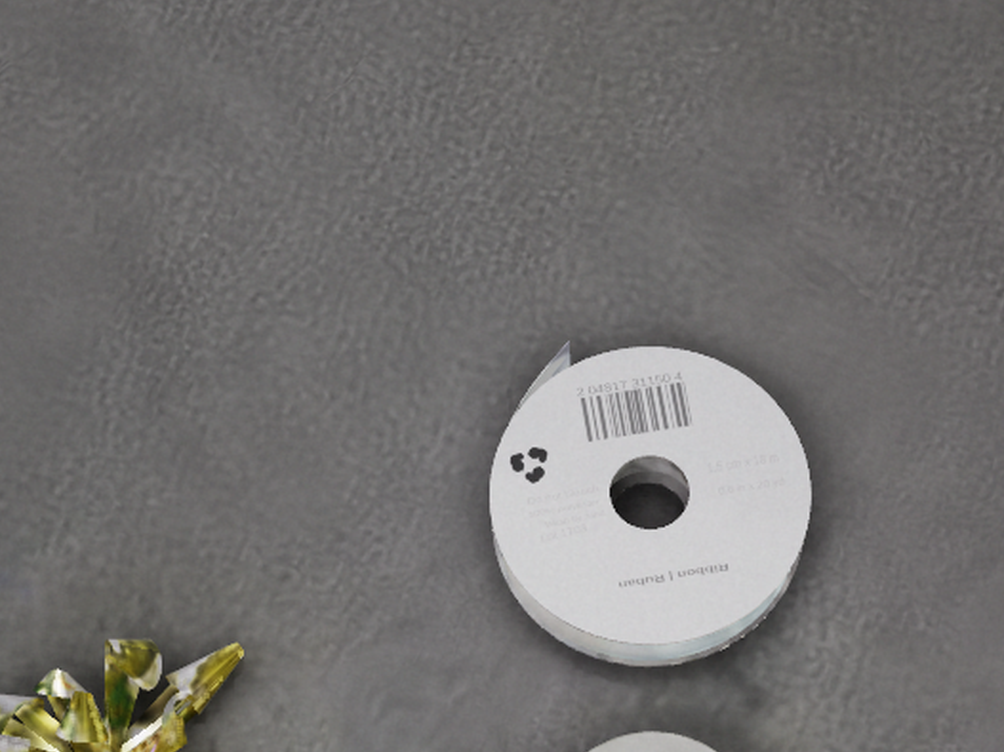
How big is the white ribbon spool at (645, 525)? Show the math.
Physical size: about 8.4 cm
Endpoints: (628, 666), (668, 348)
Apparent size = sqrt((668 - 628)^2 + (666 - 348)^2) = 321 px
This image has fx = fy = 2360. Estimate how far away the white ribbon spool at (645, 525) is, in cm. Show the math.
Distance = focal length * physical size / apparent size = 2360 * 8.4 / 321 = 61.8 cm
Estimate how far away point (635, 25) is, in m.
0.667
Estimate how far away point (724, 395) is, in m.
0.611
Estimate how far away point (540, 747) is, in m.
0.608
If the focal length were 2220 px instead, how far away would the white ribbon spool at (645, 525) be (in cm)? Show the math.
Distance = focal length * physical size / apparent size = 2220 * 8.4 / 321 = 58.1 cm
